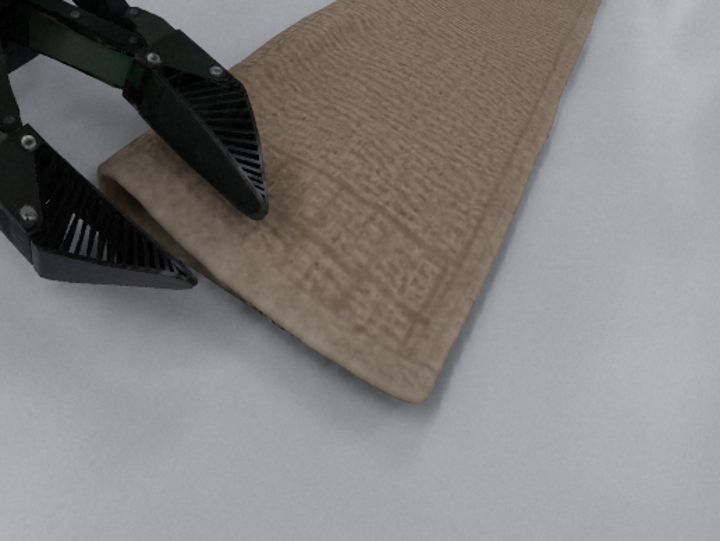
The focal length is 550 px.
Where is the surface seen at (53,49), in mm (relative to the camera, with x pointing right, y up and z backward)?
(-119, 87, -179)

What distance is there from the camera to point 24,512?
142 millimetres

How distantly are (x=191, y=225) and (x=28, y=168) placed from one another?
66 mm

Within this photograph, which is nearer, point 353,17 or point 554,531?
point 554,531

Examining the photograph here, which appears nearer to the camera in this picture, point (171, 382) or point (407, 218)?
point (171, 382)

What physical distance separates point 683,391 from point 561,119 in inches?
7.51

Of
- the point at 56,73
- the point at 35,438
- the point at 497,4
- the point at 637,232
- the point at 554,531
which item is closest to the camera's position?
the point at 35,438

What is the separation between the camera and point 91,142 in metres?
0.24

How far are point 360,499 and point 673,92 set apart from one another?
0.44 meters

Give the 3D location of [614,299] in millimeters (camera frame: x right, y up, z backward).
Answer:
(128, -14, -254)

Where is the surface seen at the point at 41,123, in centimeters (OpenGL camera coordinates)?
(-16.0, 7.5, -23.7)

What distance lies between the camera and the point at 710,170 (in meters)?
0.36

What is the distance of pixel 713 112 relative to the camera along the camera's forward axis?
0.43 meters

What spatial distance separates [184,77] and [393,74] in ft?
0.49

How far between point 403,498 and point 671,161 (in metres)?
0.31

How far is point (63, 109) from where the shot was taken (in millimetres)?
245

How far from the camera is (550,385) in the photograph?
21.7 centimetres

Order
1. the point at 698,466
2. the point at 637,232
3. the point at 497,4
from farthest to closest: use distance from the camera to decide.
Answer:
1. the point at 497,4
2. the point at 637,232
3. the point at 698,466

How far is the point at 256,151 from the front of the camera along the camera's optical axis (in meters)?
0.19

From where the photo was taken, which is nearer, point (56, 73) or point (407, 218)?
point (407, 218)

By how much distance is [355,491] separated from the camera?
175mm

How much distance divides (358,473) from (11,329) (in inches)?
5.47

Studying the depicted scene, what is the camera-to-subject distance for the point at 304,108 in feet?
0.88
